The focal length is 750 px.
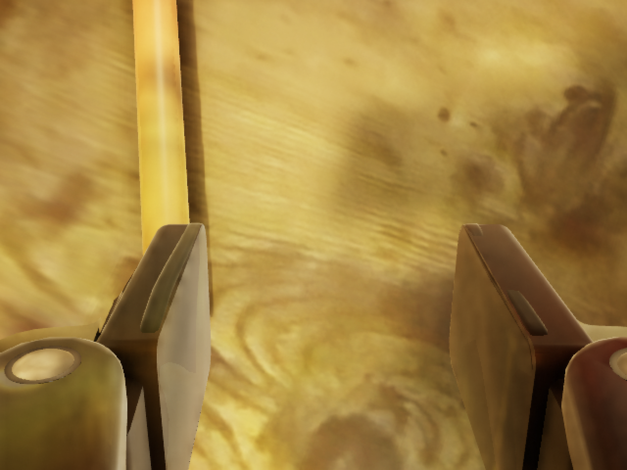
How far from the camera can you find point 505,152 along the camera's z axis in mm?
212

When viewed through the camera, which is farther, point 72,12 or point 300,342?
point 72,12

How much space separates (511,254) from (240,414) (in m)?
0.112

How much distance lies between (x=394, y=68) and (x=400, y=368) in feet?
0.285

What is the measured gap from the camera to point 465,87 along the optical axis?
21.8 centimetres

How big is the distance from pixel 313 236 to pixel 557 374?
0.135 m

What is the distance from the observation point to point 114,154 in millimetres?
202

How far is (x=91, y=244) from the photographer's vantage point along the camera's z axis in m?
0.194

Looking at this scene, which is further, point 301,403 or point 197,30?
point 197,30

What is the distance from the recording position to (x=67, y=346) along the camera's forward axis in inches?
2.43

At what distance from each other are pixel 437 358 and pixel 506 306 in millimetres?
119

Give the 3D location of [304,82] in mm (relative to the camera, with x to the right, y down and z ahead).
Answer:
(-3, -44, 214)

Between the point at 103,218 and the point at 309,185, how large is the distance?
55 mm

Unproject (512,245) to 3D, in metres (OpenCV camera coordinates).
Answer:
(0.025, 0.001, 0.092)

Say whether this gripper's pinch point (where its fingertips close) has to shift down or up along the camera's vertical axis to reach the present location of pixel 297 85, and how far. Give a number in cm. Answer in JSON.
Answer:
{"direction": "up", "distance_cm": 5.0}

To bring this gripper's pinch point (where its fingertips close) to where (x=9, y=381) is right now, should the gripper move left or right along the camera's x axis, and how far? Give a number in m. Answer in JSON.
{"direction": "left", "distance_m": 0.026}

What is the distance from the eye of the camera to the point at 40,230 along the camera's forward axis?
0.638 feet

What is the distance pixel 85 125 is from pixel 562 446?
0.558 feet

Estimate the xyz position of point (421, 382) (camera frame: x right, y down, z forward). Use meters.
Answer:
(0.028, 0.038, 0.191)

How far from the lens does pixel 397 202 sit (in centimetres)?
20.5

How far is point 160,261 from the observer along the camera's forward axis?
0.087 metres

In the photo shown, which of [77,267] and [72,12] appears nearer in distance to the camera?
[77,267]

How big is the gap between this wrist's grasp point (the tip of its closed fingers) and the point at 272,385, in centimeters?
8.8

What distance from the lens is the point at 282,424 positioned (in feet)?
0.606

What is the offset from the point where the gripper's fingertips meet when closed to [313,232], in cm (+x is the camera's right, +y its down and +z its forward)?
(-0.3, -0.8, 9.4)
